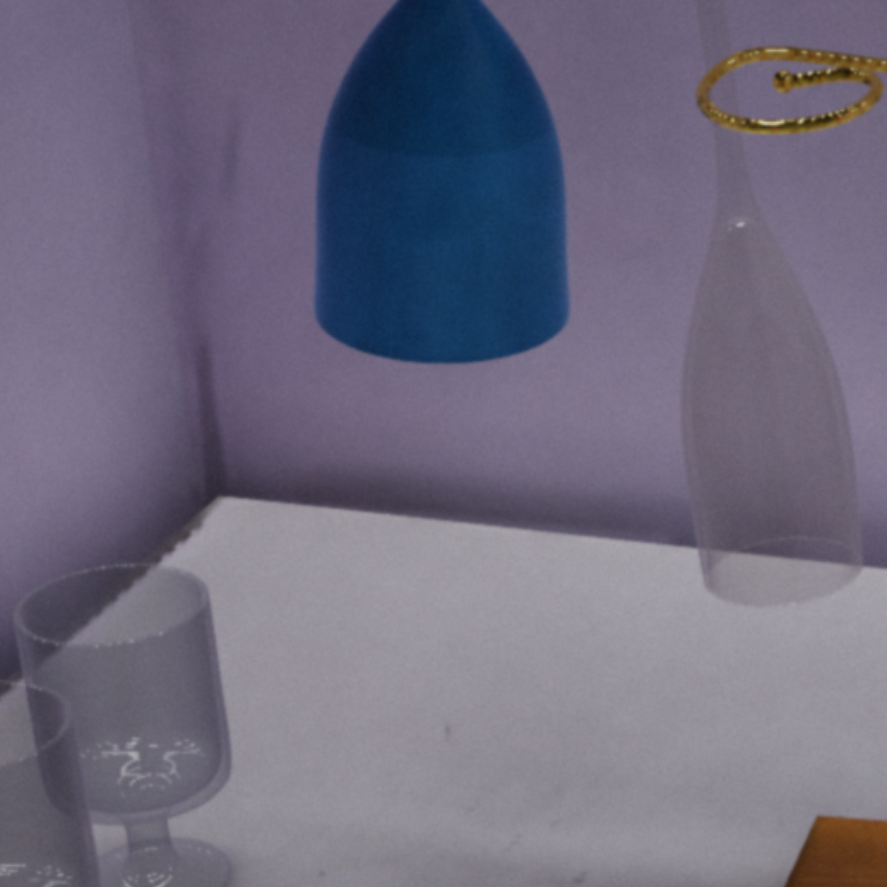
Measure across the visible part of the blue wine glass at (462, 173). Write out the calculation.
Actual size: about 7.7 cm
Opposite edges: (317, 173), (564, 173)
Size in pixels = 564 - 317 = 247 px
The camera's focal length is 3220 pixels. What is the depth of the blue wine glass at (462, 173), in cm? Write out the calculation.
Depth = focal length * actual size / size in pixels = 3220 * 7.7 / 247 = 100.4 cm
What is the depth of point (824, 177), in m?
1.32
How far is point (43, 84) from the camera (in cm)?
134.5
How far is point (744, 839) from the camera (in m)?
1.20
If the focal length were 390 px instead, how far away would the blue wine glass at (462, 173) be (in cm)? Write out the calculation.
Depth = focal length * actual size / size in pixels = 390 * 7.7 / 247 = 12.2 cm
